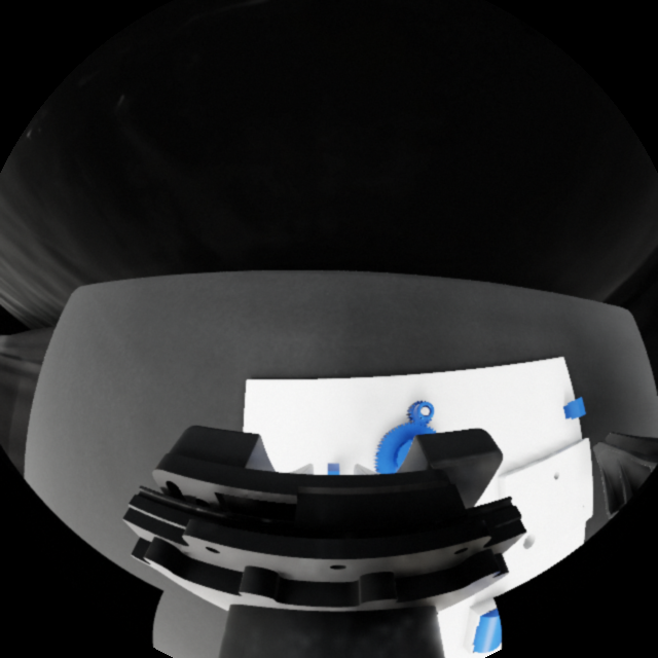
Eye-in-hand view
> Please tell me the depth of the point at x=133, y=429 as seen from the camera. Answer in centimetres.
19.5 cm
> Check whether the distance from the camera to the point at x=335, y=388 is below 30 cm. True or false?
True
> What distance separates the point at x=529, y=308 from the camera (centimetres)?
26.7 cm
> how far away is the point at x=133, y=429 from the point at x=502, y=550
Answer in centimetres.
30.2 cm
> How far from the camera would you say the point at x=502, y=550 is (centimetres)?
2.8 cm
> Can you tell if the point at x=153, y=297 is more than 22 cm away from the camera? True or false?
True
